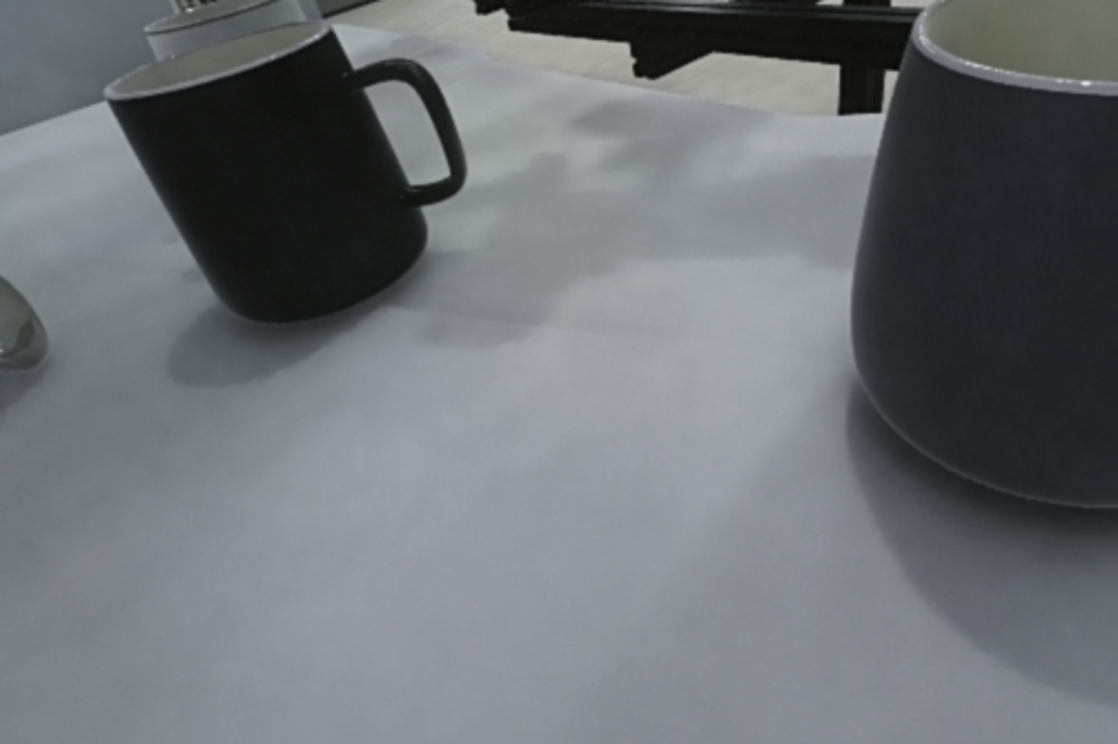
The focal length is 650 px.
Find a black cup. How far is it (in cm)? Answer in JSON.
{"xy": [210, 116], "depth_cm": 21.3}
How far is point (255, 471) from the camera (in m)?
0.201
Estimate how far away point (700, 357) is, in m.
0.201
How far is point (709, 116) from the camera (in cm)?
34.8
